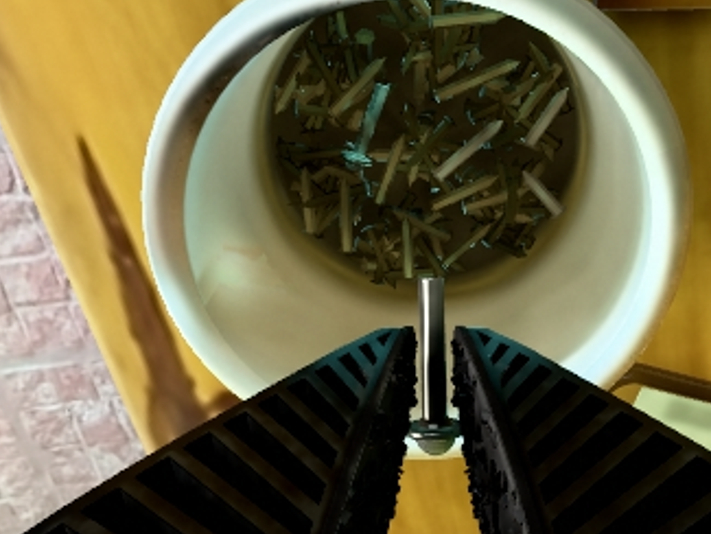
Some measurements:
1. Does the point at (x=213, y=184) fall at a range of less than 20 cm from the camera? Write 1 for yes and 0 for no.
1
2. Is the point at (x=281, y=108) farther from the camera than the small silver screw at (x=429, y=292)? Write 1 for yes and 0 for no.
1
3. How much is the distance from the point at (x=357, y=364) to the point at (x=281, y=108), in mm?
111
